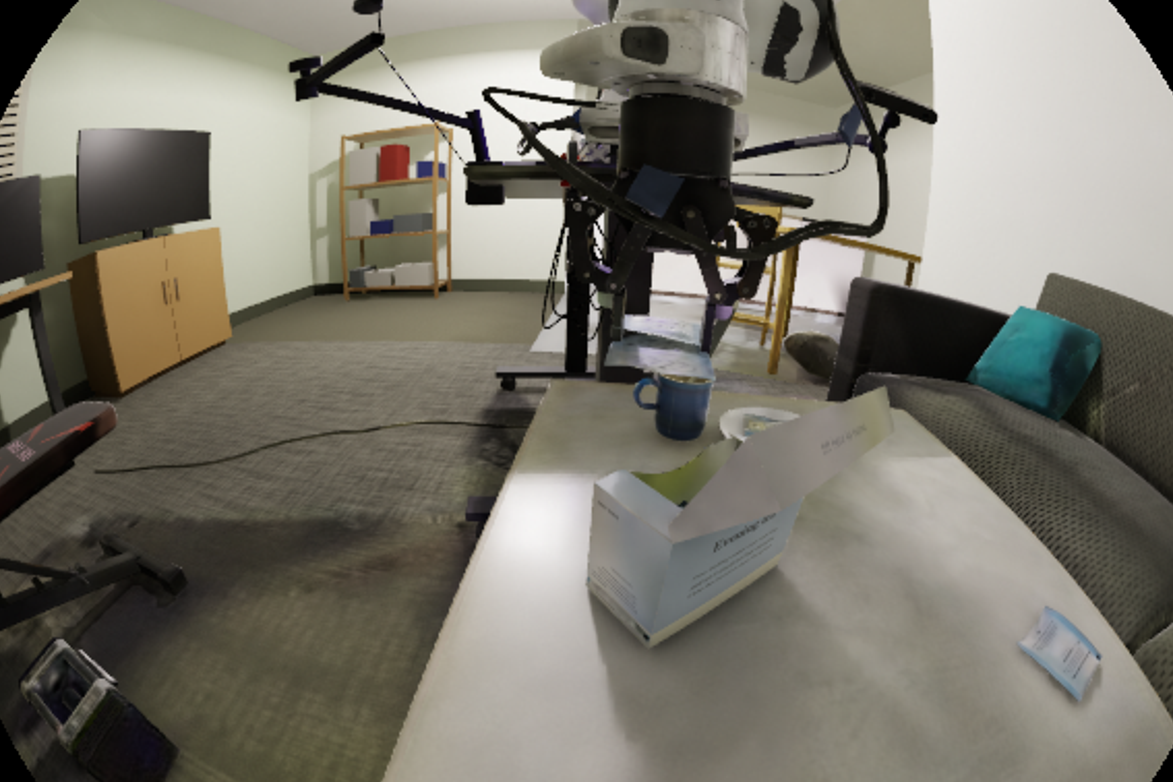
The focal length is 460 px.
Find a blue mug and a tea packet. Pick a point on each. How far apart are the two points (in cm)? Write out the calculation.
Blue mug: at (677, 420), depth: about 46.9 cm
Tea packet: at (1058, 642), depth: about 18.7 cm
Offset in the image plane: about 31.3 cm
Depth offset = 46.9 - 18.7 = 28.2 cm
Distance = sqrt(offset in the image plane^2 + depth offset^2) = sqrt(31.3^2 + 28.2^2) = 42.1 cm
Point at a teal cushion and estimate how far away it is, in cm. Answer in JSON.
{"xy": [1027, 377], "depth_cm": 64.5}
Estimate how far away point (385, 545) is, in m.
0.921
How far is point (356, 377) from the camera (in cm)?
185.4
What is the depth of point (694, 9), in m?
0.179
